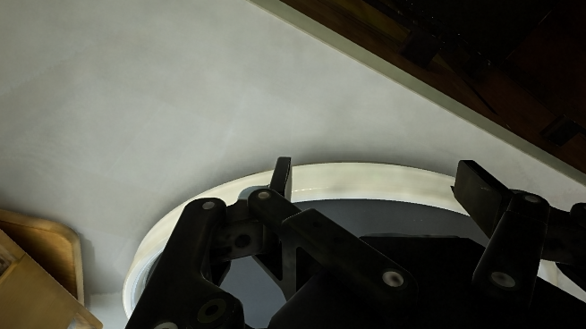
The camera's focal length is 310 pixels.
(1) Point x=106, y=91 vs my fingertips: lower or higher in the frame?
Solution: Higher
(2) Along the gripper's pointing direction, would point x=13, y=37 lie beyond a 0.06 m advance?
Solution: Nope
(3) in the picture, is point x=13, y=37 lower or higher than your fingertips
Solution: Higher
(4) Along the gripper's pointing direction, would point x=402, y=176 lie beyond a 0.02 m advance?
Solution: Yep
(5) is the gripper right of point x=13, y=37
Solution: Yep
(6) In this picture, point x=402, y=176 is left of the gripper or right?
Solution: Right
